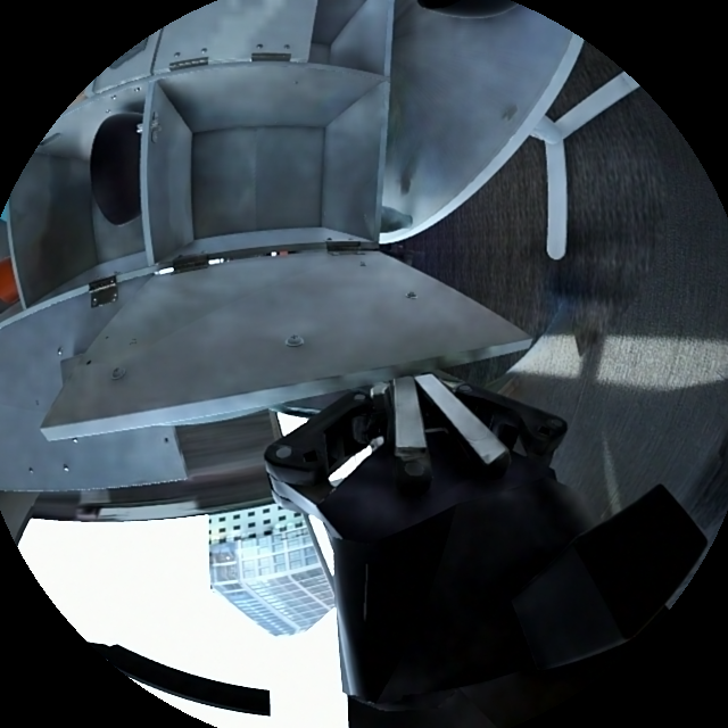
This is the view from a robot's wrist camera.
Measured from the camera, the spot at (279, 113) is 31.4 centimeters away.
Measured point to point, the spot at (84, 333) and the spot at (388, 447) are 37.6 centimeters apart.
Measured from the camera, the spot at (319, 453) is 8.5 centimeters away.
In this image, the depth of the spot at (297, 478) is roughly 8.1 centimeters.
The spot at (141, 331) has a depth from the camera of 13.1 centimeters.
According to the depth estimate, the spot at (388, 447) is 9.2 centimeters from the camera.
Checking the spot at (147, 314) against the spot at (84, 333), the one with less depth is the spot at (147, 314).
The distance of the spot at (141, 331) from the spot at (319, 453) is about 14.4 centimeters.
